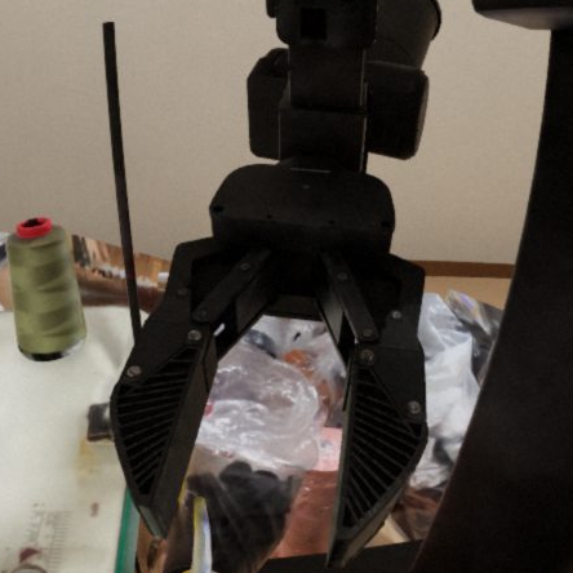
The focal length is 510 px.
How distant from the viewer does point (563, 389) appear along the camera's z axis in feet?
0.813

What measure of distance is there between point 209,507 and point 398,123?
364 mm

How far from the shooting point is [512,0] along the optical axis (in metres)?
0.212

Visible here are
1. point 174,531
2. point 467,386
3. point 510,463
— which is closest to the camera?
point 510,463

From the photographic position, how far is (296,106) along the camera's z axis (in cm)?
23.6

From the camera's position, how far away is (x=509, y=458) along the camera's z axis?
29.4 centimetres

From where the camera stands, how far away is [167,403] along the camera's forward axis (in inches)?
5.97

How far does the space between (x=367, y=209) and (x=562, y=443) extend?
17.0cm

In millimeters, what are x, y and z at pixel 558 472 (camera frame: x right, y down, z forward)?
(156, 97, 244)

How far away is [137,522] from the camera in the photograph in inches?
11.49

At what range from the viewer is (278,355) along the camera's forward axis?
1045 millimetres

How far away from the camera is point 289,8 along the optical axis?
19.4 cm

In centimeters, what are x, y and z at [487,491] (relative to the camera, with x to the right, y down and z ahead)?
(14.3, 13.6, 31.5)

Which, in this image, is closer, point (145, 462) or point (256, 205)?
point (145, 462)

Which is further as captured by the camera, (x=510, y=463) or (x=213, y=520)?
(x=213, y=520)

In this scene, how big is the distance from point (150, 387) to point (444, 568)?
336 millimetres

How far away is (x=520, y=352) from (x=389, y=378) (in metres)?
0.173
